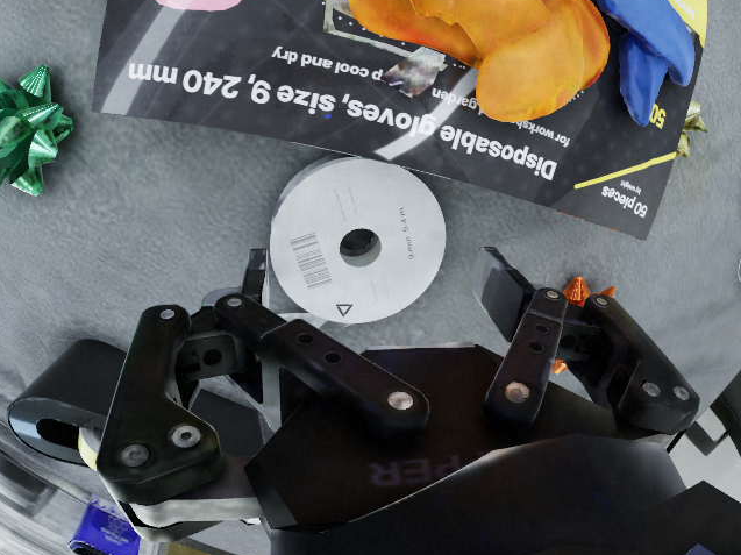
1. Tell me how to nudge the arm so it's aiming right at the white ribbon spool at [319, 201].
Left by 2.2 centimetres, then up by 1.9 centimetres.
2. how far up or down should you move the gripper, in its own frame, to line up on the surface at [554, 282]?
Down by 3.7 centimetres.
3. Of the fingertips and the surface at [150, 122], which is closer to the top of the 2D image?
The surface at [150, 122].
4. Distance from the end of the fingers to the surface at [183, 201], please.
Roughly 9.5 centimetres.
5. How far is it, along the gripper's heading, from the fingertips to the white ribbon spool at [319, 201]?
Roughly 1.4 centimetres.
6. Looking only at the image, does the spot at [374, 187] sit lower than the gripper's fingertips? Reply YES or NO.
NO.
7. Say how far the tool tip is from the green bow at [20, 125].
Roughly 17.1 centimetres.
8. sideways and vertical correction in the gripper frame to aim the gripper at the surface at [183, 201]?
Left by 8.8 centimetres, then up by 1.5 centimetres.
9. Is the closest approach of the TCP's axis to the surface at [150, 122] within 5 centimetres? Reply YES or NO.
NO.
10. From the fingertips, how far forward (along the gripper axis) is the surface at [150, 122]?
Roughly 3.4 centimetres.
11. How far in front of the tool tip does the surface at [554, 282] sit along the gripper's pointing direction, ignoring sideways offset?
Roughly 3.3 centimetres.
